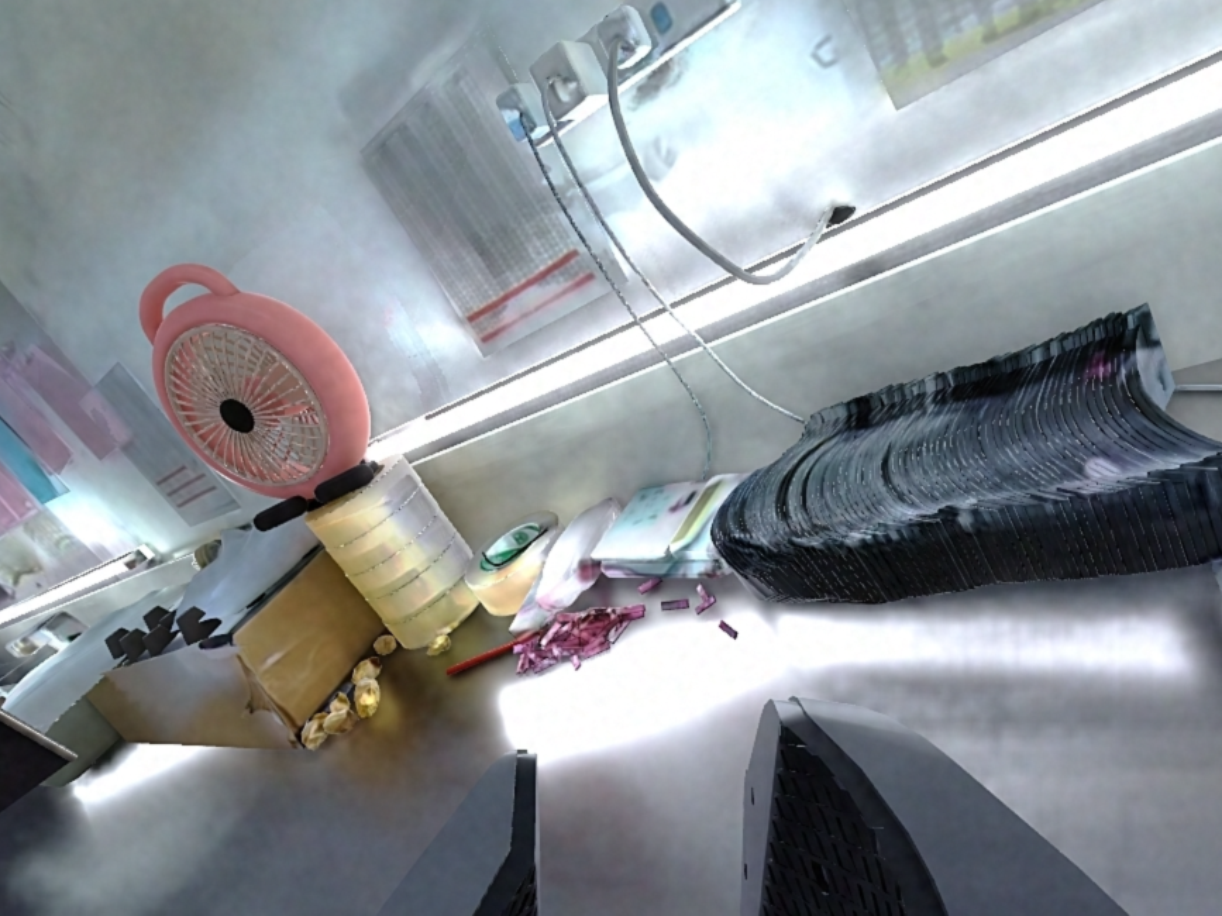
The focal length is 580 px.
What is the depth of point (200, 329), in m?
0.573
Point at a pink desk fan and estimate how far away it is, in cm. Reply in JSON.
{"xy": [210, 357], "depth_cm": 60.5}
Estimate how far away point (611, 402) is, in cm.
62.0
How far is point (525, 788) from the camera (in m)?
0.067
